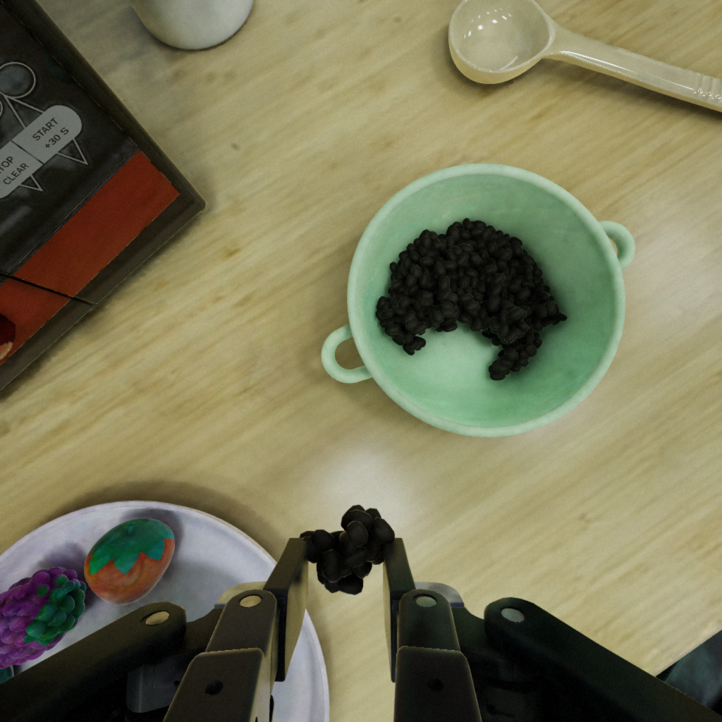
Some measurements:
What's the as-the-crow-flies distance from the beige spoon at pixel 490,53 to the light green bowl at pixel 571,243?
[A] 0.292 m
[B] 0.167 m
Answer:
B
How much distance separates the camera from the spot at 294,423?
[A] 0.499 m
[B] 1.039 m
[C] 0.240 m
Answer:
C
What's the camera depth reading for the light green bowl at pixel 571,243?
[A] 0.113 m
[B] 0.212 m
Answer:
B
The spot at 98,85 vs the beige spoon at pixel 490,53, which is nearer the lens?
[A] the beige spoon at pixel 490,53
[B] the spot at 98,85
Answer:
B
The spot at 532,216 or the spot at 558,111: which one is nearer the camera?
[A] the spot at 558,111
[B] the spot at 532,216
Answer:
B
